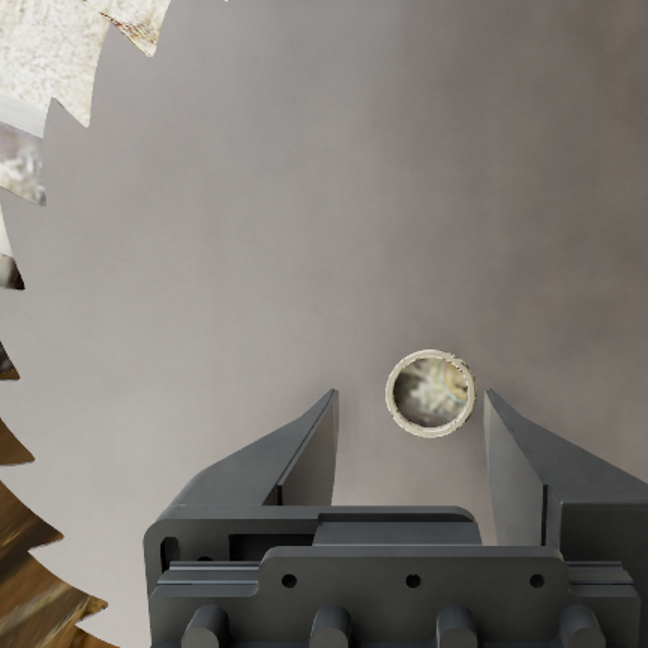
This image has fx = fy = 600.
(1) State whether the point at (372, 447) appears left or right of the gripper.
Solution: Left.
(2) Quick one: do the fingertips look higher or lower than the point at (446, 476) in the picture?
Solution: Higher.
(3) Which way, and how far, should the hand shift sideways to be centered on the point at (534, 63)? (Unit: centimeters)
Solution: 3.9 centimeters to the right.
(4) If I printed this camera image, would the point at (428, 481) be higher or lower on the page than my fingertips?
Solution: Lower.
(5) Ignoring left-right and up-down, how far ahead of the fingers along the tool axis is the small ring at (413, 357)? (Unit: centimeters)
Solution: 1.2 centimeters.
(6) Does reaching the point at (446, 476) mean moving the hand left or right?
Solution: Right.
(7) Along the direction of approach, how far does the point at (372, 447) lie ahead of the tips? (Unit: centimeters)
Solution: 1.2 centimeters.
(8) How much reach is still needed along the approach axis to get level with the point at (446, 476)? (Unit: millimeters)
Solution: 12 millimeters.
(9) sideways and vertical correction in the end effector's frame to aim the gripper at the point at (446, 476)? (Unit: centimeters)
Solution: 1.2 centimeters to the right / 2.9 centimeters down.
